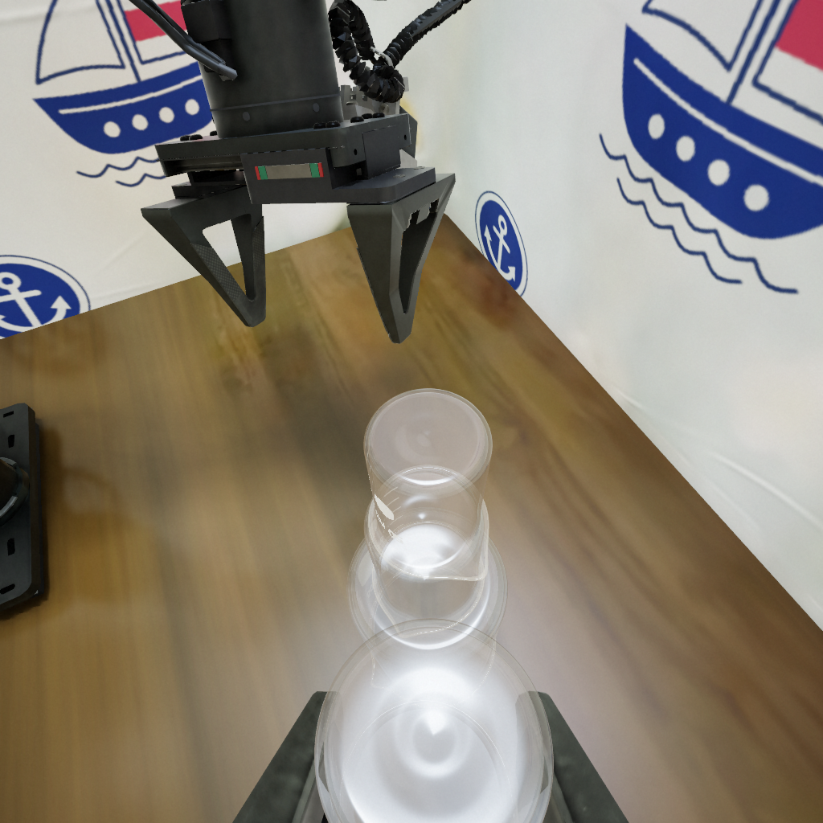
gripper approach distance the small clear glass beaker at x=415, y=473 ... 7 cm.
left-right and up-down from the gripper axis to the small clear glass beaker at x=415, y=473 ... Left: 0 cm / up: 1 cm.
